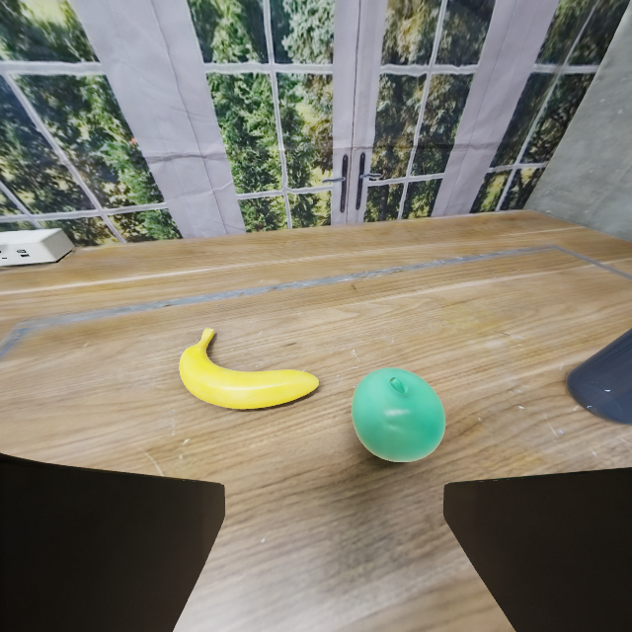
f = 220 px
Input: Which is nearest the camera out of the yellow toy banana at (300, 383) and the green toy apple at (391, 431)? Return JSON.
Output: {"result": "green toy apple"}
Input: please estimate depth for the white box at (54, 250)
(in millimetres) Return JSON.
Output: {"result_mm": 439}
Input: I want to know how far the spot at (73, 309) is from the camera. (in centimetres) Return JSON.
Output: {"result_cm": 33.7}
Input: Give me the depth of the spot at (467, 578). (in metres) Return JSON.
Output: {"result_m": 0.143}
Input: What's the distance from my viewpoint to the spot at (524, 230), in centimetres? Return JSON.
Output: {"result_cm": 60.4}
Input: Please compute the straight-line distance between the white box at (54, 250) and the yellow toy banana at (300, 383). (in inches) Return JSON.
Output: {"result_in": 23.4}
